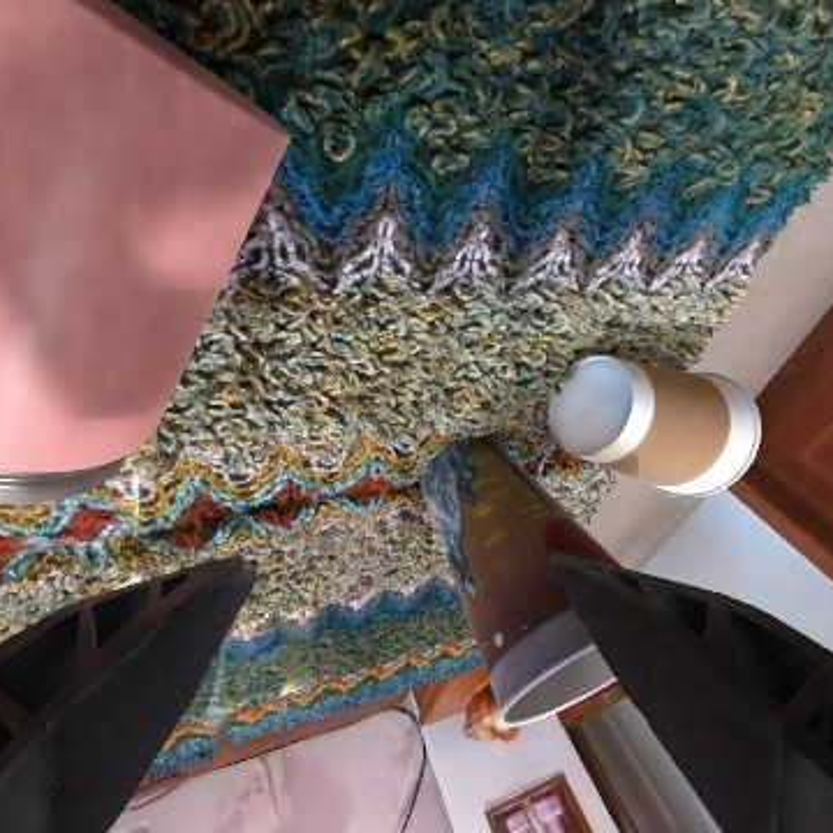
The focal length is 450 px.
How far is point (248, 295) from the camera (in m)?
0.160
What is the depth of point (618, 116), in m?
0.168
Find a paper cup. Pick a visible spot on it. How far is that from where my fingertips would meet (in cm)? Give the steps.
Where the fingertips would meet: pixel (400, 571), depth ≈ 11.9 cm
Paper cup: pixel (628, 403), depth ≈ 21.4 cm
Forward = object depth - fingertip depth = 21.4 - 11.9 = 9.5 cm
Right of the fingertips ≈ 11.0 cm
Down from the fingertips ≈ -4.7 cm
Total distance = sqrt(forward^2 + right^2 + down^2) = sqrt(9.5^2 + 11.0^2 + (-4.7)^2) = 15.3 cm
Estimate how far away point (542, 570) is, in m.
0.186
